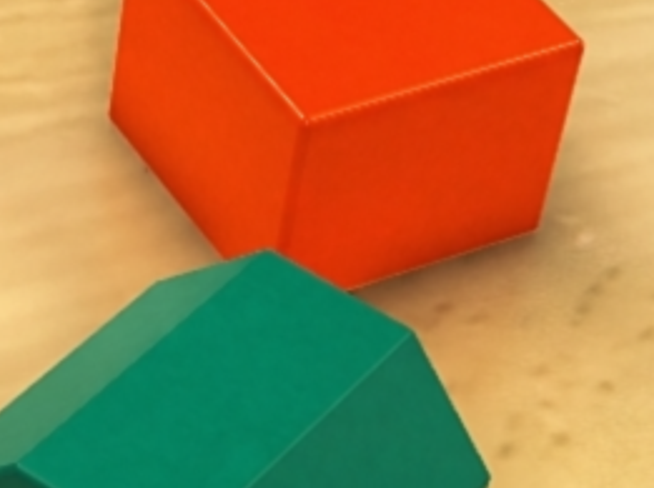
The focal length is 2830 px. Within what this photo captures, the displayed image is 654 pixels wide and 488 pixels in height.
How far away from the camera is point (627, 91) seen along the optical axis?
13.42 inches

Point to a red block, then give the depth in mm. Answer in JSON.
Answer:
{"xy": [419, 43], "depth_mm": 295}

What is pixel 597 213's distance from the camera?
1.057ft

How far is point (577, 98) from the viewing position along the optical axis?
338 mm

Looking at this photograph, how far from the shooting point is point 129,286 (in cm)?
30.0

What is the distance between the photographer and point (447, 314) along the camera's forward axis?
305mm

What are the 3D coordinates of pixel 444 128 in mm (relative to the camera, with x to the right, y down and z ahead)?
(12, -12, 295)

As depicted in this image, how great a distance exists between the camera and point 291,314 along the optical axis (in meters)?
0.245

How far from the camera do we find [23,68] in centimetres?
32.5

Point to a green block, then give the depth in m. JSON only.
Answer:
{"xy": [332, 456], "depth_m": 0.236}

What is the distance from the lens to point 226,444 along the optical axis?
0.232 meters
